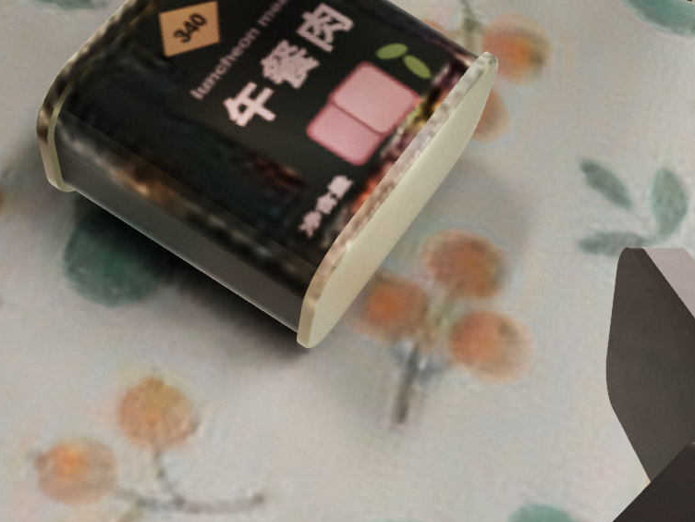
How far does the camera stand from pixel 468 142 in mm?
379

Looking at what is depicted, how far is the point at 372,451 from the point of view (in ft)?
1.086

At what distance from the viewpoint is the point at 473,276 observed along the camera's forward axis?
1.175 feet

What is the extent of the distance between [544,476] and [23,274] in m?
0.157

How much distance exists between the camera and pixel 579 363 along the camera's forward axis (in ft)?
1.145

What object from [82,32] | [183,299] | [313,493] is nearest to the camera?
[313,493]

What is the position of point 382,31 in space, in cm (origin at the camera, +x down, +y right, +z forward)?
(-6.2, 0.9, 32.7)

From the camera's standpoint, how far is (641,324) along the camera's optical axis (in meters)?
0.145

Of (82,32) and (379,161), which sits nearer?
(379,161)

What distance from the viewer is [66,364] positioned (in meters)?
0.333

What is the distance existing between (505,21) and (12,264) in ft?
0.585

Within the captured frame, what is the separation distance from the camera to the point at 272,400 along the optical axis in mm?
334

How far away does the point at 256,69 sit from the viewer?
1.042 ft

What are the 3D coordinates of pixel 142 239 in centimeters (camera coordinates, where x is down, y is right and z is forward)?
(-0.6, -6.0, 35.2)

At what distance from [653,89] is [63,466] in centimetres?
22.0

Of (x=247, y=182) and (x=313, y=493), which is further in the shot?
(x=313, y=493)

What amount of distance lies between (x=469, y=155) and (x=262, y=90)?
8.7 centimetres
